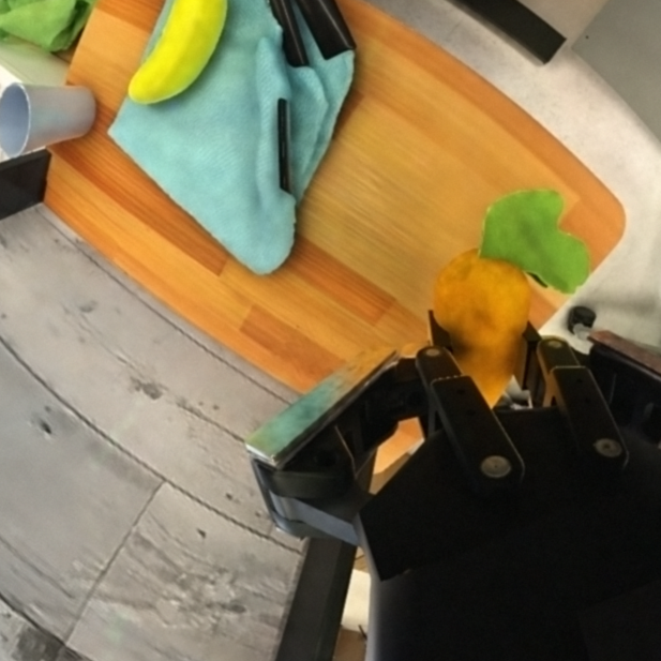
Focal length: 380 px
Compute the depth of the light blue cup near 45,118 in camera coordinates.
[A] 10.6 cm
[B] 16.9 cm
B
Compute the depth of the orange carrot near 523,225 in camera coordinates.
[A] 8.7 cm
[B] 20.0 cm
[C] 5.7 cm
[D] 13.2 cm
D
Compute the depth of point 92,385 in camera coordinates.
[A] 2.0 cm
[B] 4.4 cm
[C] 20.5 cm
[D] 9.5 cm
C
